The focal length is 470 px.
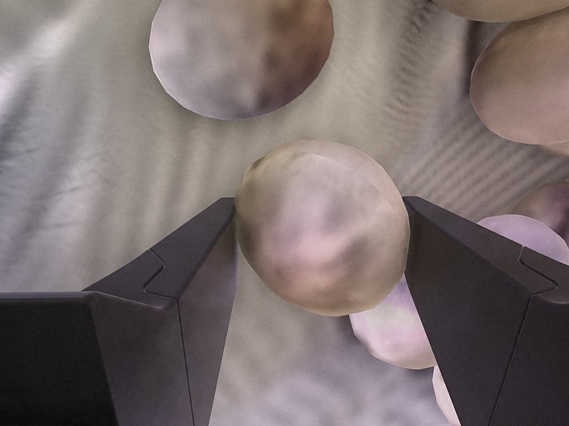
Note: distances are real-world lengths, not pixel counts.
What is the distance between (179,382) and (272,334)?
8.3 centimetres

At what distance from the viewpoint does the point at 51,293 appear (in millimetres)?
40

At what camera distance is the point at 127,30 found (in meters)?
0.129

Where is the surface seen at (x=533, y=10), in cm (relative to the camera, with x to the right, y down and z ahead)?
(5.6, -4.6, 10.7)

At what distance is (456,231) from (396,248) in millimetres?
13

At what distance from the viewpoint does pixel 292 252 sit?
0.092m

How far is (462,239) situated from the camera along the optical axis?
8.4 centimetres

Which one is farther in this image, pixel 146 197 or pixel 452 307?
pixel 146 197

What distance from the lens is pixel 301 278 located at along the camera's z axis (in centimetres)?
9.5

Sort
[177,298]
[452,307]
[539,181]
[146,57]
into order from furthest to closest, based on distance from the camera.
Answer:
[539,181]
[146,57]
[452,307]
[177,298]

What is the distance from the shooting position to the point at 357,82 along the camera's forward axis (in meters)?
0.142

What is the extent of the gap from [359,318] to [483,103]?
0.224ft

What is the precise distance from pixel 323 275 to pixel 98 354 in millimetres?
57

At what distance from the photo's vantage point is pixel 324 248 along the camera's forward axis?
91mm

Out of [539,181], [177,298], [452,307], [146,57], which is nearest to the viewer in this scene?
[177,298]

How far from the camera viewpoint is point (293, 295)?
0.329ft

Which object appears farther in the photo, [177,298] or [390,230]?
[390,230]

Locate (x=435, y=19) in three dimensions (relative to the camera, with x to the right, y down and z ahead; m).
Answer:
(0.046, -0.059, 0.144)

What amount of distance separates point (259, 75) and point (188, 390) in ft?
0.221

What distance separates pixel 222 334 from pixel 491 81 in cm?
9.1

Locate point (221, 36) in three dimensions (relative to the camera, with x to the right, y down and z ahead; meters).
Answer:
(-0.013, -0.038, 0.101)

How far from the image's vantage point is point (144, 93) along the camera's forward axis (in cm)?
13.5

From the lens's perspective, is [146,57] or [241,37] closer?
[241,37]
